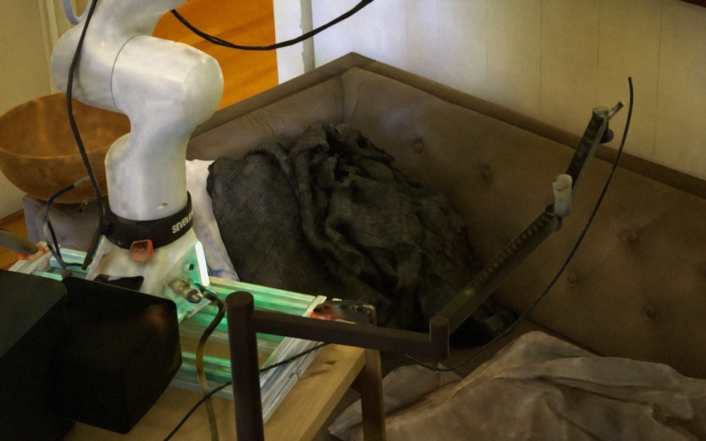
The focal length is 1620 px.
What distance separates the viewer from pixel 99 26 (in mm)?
2148

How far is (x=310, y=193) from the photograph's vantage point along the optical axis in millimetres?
2726

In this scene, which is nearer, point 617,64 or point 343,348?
point 343,348

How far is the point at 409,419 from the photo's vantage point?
8.276 feet

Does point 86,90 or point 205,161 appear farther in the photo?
point 205,161

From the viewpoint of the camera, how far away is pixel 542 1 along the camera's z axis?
2890 mm

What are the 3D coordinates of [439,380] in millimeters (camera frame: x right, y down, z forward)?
(143, 263, 2662)

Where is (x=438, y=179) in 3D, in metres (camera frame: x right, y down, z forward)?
(0.156, -0.075, 2.973)

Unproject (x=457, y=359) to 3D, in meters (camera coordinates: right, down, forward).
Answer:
(0.177, 0.235, 2.743)

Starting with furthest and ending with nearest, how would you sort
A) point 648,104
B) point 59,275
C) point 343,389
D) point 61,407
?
point 648,104
point 59,275
point 343,389
point 61,407

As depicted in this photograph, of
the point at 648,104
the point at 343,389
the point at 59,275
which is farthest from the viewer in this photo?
the point at 648,104

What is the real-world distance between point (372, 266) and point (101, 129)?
57.9 cm

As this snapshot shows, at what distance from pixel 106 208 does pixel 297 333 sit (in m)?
0.460

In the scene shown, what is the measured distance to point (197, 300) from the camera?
2215mm

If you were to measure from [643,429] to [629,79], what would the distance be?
0.584 m

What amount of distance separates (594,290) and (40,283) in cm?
106.1

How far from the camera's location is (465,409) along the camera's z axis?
99.64 inches

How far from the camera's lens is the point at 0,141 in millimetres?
2800

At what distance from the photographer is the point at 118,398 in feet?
6.708

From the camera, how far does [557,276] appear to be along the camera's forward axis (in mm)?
2203

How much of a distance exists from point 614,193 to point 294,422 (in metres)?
0.870

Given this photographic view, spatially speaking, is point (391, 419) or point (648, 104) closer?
point (391, 419)

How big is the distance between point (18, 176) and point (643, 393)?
3.529ft
